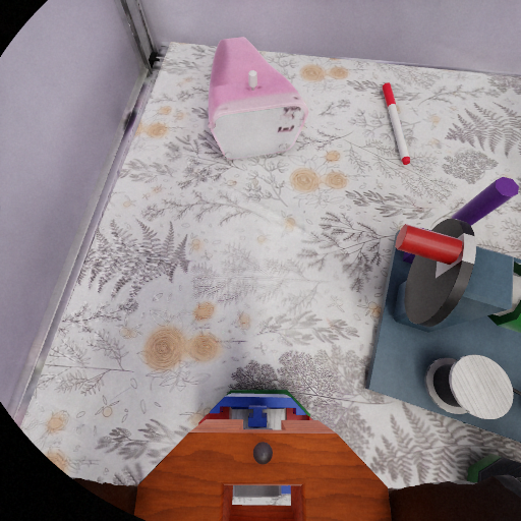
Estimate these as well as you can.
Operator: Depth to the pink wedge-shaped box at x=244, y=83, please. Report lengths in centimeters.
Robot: 35.5 cm
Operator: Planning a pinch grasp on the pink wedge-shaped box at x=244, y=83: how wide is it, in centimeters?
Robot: 10.3 cm
